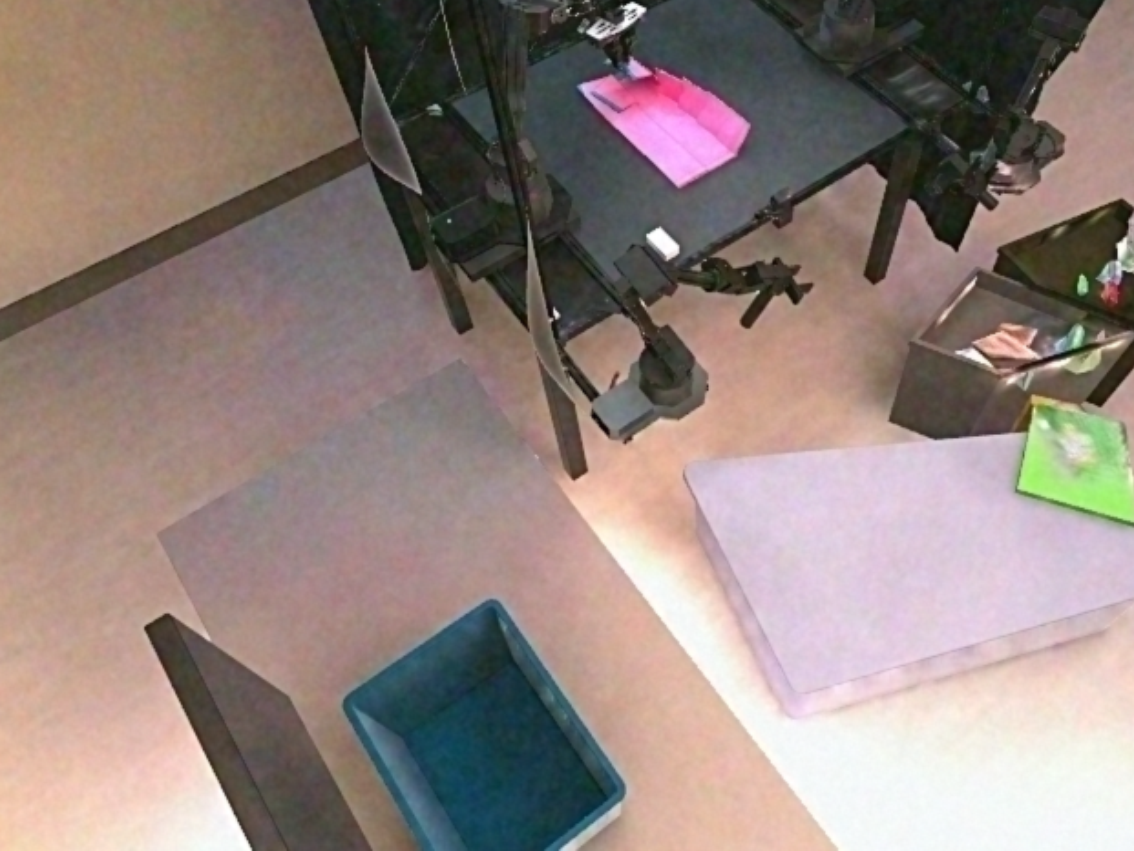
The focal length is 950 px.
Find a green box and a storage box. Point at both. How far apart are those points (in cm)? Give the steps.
Green box: pixel (1098, 475), depth ≈ 223.7 cm
Storage box: pixel (877, 614), depth ≈ 208.1 cm
Gap in the image plane ≈ 62.5 cm
Depth gap = 223.7 - 208.1 = 15.6 cm
Straight-line distance = √(gap in the image plane² + depth gap²) = √(62.5² + 15.6²) = 64.4 cm
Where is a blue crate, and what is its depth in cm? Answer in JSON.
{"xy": [477, 756], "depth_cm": 153.3}
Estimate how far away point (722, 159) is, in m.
2.161
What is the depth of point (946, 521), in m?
2.195
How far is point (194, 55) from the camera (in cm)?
258.7
